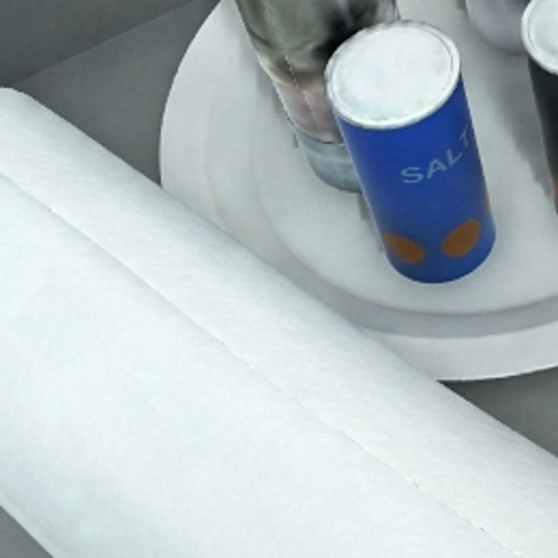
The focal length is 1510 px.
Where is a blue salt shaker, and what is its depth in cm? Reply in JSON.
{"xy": [445, 194], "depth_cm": 47.2}
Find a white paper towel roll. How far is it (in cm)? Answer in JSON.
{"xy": [299, 443], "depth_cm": 37.7}
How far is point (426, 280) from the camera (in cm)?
50.9
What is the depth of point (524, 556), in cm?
34.2
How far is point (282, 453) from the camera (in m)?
0.38
